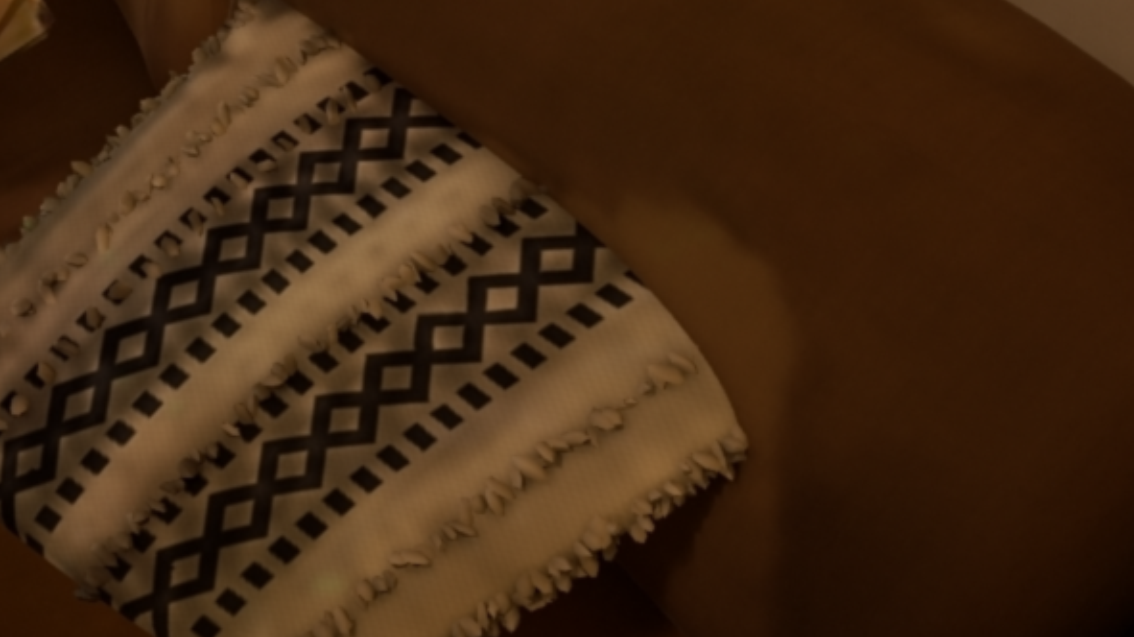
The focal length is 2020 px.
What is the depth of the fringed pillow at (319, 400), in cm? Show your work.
Actual size ≈ 38.8 cm
Endpoints: (117, 610), (532, 182)
Size in the image = √((532 - 117)² + (610 - 182)²) = 596 px
Depth = focal length × actual size / size in the image = 2020 × 38.8 / 596 = 131.5 cm
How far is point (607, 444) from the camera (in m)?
1.253
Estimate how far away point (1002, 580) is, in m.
1.150
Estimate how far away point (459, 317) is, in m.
1.288
